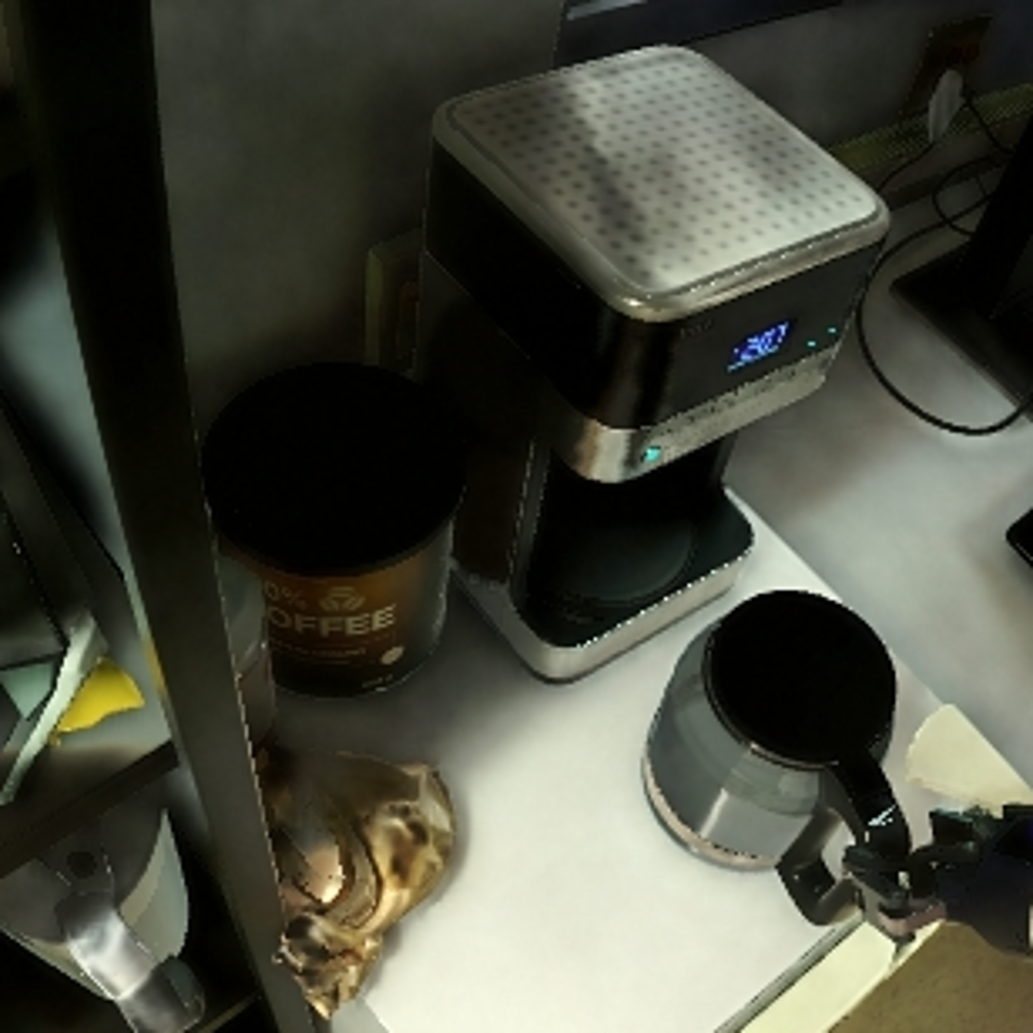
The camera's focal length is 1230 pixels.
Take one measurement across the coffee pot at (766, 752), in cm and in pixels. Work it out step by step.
Actual size ≈ 18.7 cm
Edge pixels: (729, 871), (867, 624)
Apparent size = sqrt((867 - 729)^2 + (871 - 624)^2) = 283 px
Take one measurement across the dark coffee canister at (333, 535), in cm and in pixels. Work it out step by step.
Actual size ≈ 22.9 cm
Edge pixels: (333, 362), (333, 700)
Apparent size = 700 - 362 = 338 px
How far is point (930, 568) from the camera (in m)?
1.178
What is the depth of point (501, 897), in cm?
78.9
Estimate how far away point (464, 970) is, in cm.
75.8
